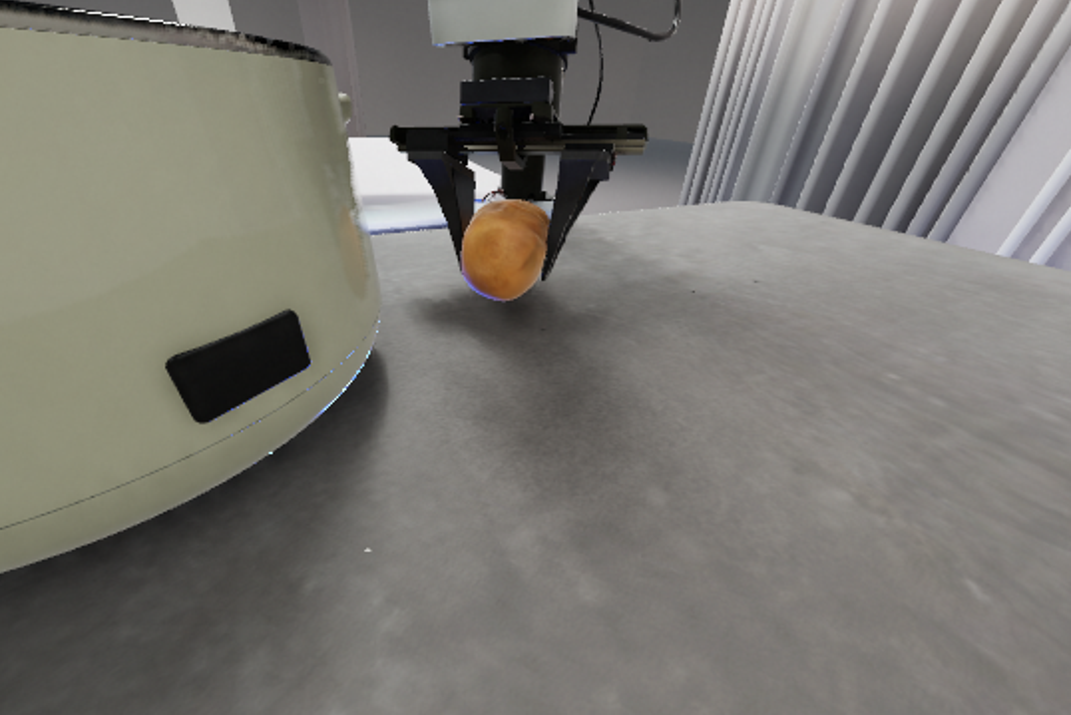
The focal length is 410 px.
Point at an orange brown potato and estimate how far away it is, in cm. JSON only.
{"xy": [502, 267], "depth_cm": 24.7}
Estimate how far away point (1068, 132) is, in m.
0.772
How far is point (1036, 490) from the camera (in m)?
0.166
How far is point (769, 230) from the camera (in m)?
0.504
